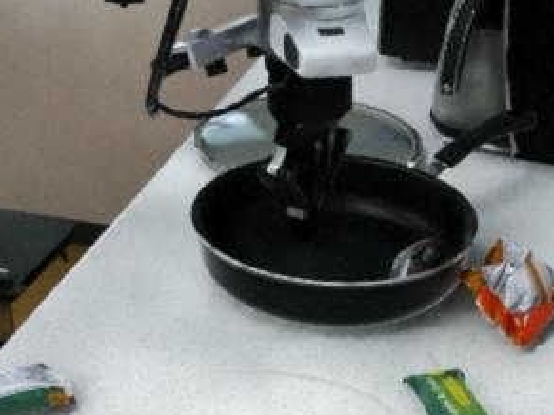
I need to know which of the green snack bar near (448,408) and the surface at (147,168) is farther from the camera.
Answer: the surface at (147,168)
Which of the surface at (427,191) and the surface at (18,48) is at the front, depth-wise?
Answer: the surface at (427,191)
Determine the additional camera distance of the surface at (149,27) over the surface at (412,379). Write numbers in words.
Answer: six feet
Need the camera-distance difference: the surface at (39,141) minus the surface at (164,193). Write numbers in words.
Answer: five feet
how far the green snack bar near (448,408) from the surface at (39,141)
Write numbers in words.
Answer: seven feet
how far away is the surface at (412,379) from the surface at (147,168)
Write numbers in words.
Answer: six feet
